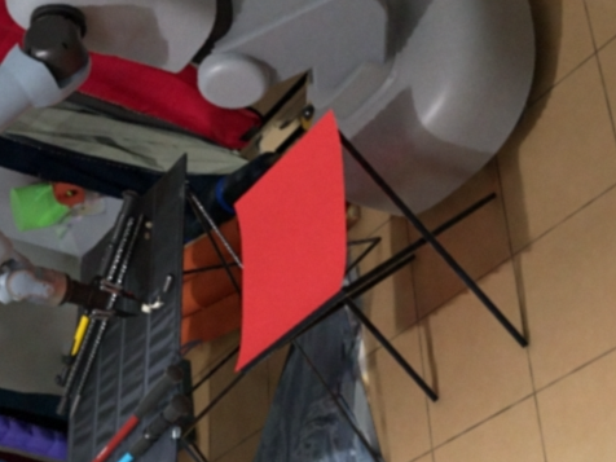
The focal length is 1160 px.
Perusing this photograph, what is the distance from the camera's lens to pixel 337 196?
6.911 ft

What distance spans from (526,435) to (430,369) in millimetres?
344

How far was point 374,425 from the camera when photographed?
2.548m

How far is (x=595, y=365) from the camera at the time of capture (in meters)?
2.041

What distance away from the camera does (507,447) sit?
217.0 cm

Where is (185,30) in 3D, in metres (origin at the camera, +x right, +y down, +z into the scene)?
(-0.237, -0.387, 2.264)

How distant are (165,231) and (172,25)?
48.8 centimetres

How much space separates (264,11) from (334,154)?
1.153 ft

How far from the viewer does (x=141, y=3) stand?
2.195m

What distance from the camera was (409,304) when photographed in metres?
2.564

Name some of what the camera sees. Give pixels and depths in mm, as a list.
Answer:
- blue trekking pole (155,432): 2246 mm
- red folding stool (312,231): 2147 mm

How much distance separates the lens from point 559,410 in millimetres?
2084

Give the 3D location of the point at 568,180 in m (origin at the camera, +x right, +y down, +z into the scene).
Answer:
(0.502, -0.096, 2.240)

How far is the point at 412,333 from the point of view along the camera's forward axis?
252.6cm
